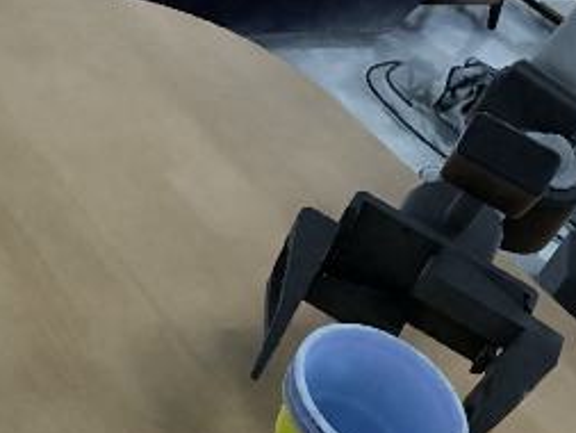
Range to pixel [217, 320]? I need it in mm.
496

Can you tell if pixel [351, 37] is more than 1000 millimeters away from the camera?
yes

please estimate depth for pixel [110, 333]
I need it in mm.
457

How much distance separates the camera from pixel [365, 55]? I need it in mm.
2039

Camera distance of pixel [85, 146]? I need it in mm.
569

